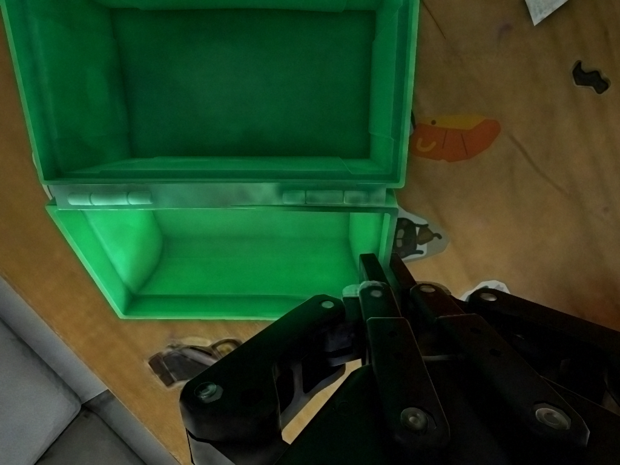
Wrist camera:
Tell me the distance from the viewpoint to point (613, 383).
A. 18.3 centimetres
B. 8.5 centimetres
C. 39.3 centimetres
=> B
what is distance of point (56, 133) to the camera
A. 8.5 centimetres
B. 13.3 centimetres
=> B
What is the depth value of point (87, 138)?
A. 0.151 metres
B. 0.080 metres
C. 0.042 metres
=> A
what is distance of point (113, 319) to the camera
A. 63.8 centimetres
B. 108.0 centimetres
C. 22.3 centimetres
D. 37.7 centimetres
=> C
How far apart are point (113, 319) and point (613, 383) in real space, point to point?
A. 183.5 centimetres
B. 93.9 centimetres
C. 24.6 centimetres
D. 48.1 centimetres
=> C
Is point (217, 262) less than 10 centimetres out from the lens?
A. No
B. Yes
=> A
